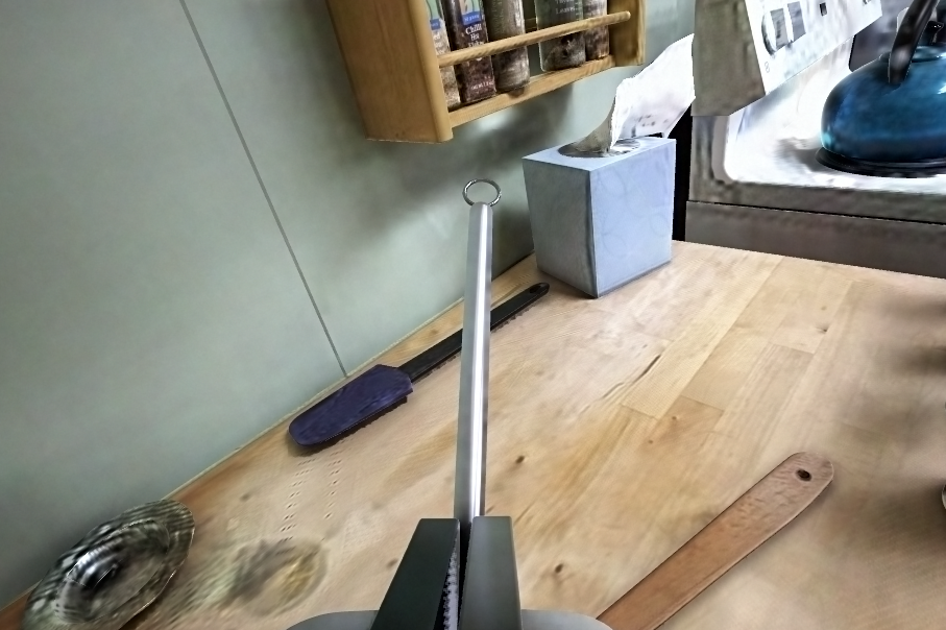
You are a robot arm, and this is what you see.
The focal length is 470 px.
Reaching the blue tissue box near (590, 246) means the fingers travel 97 mm to the right, 133 mm up and 385 mm forward.
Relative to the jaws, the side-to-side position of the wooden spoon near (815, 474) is 193 mm to the right.
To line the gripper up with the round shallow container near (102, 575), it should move 256 mm to the left and 114 mm down.
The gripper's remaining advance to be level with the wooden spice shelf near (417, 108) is 268 mm.
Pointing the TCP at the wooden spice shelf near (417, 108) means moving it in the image up.
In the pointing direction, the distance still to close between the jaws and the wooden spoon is 195 mm.
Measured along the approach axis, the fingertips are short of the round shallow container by 228 mm.
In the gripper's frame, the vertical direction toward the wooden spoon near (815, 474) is down.
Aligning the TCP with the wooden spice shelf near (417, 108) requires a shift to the left.
